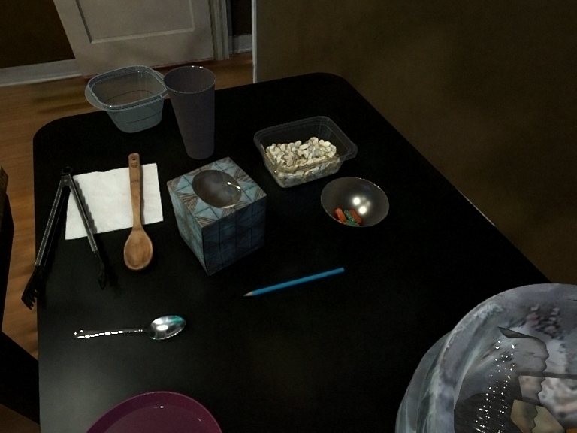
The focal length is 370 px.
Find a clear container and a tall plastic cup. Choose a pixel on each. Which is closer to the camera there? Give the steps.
Clear container: pixel (309, 130), depth ≈ 82.8 cm
Tall plastic cup: pixel (199, 98), depth ≈ 68.6 cm
Compare the depths: 68.6 < 82.8
Closer: tall plastic cup
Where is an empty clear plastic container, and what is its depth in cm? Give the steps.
Pixel: (138, 86)
Edges: (119, 68), (136, 132)
Span in the image = sqrt((136 - 119)^2 + (132 - 68)^2) = 66 px
True span ≈ 16.0 cm
Distance = focal length * true span / span in the image = 370 * 16.0 / 66 = 89.7 cm
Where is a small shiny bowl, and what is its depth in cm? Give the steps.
Pixel: (349, 195)
Edges: (321, 205), (388, 205)
Span in the image = 388 - 321 = 67 px
True span ≈ 12.2 cm
Distance = focal length * true span / span in the image = 370 * 12.2 / 67 = 67.4 cm
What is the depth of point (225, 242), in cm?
58.8
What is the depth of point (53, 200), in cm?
71.2
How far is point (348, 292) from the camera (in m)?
0.618
